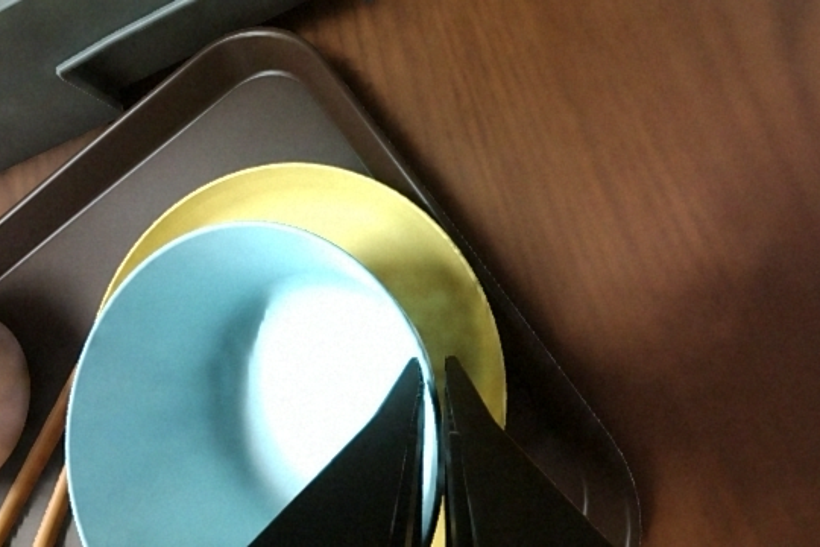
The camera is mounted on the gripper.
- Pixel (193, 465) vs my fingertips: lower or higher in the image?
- Lower.
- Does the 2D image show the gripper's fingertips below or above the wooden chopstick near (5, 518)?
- Above.
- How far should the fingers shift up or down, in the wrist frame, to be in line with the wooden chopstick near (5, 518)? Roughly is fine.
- Down: 5 in.
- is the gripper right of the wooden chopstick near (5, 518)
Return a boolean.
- True
